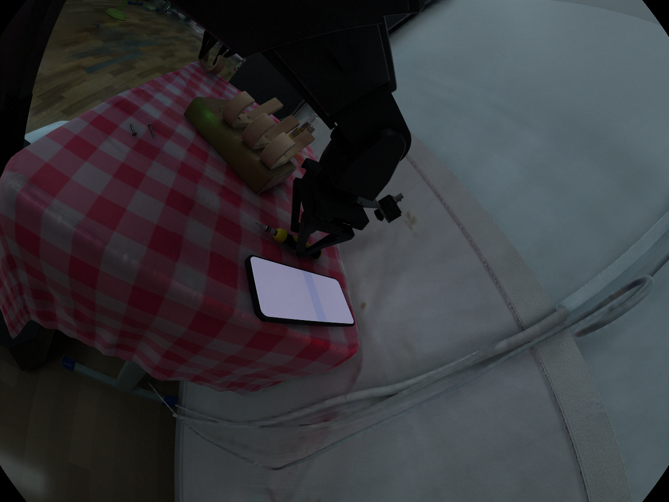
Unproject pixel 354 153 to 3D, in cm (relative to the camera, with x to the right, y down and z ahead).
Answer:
(1.9, -9.3, 25.0)

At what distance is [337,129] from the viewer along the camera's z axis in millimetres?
292

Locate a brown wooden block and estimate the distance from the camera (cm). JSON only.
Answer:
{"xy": [239, 139], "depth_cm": 36.5}

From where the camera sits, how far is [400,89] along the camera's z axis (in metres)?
0.72

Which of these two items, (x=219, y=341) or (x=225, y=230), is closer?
(x=219, y=341)

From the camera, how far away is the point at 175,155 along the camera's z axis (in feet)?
0.95

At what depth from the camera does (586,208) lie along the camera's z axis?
0.785ft

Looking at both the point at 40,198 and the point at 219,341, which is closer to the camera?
the point at 40,198

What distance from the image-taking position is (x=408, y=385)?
274 mm

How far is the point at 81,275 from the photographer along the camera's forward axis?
0.537 ft

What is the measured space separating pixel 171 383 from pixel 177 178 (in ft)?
2.70

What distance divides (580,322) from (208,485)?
2.560 feet

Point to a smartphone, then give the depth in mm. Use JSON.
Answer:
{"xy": [322, 298], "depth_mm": 345}

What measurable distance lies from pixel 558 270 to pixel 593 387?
14.6 cm

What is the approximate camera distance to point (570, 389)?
0.16 meters

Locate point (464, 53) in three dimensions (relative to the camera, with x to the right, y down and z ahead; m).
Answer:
(0.368, -0.557, 0.570)

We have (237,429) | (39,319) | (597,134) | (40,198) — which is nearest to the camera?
(40,198)

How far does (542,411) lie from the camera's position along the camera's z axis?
0.551 ft

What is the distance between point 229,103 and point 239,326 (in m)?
0.30
